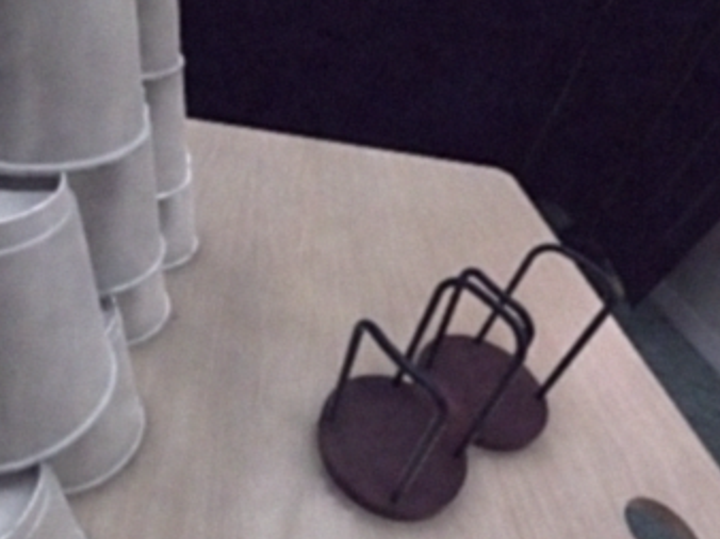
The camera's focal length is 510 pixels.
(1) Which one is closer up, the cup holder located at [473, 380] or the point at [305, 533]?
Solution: The point at [305, 533]
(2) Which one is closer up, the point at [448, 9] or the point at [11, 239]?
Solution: The point at [11, 239]
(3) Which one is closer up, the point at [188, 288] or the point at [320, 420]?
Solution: The point at [320, 420]
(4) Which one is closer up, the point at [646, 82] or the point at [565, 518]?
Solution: The point at [565, 518]
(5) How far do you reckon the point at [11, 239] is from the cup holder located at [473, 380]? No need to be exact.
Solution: 37cm
